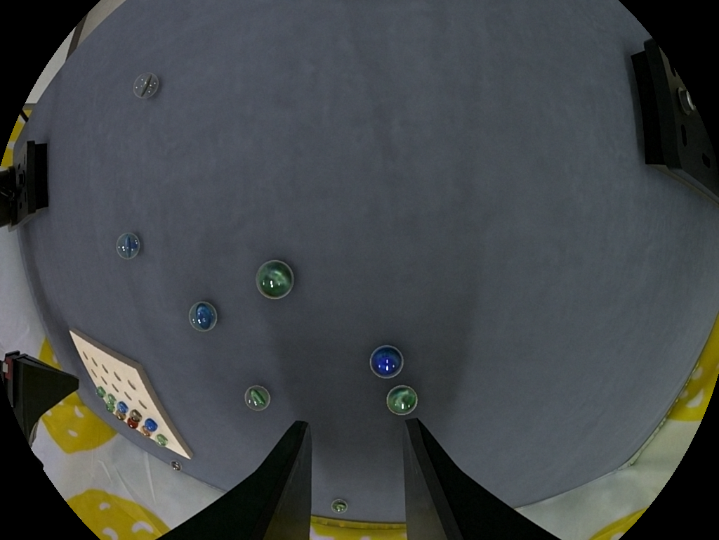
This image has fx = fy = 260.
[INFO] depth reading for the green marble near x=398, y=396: 102 millimeters.
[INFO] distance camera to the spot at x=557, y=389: 108 millimeters.
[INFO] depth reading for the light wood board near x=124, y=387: 146 millimeters.
